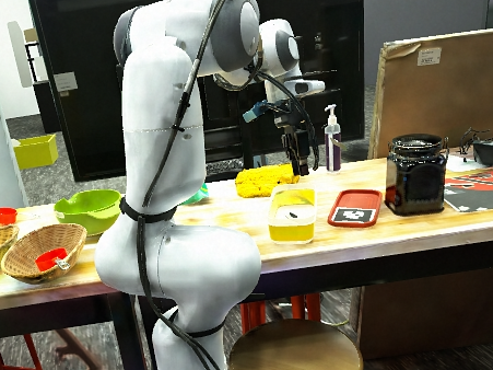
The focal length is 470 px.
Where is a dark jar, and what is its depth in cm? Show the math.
Pixel: (424, 194)
Endpoints: (414, 215), (419, 133)
Apparent size = sqrt((419 - 414)^2 + (215 - 133)^2) = 82 px
Real size ≈ 19.5 cm
Distance from the camera = focal length * real size / apparent size = 470 * 19.5 / 82 = 111.8 cm
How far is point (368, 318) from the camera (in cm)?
198.2
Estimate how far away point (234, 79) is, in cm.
103.4
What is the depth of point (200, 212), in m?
1.354
